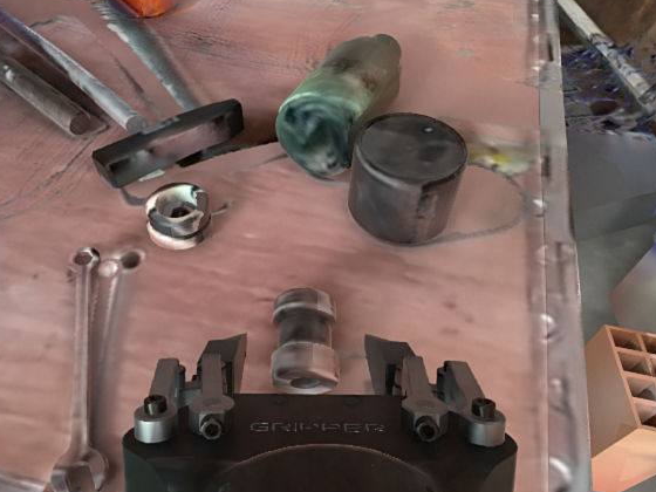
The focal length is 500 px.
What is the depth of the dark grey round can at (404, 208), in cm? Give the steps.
Physical size: about 6.2 cm
Endpoints: (348, 198), (449, 216)
Size in the image = sqrt((449 - 348)^2 + (216 - 198)^2) = 103 px
Depth = focal length * physical size / size in the image = 500 * 6.2 / 103 = 30.1 cm
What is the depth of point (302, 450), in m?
0.09
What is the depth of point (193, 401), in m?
0.12
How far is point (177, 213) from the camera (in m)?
0.31
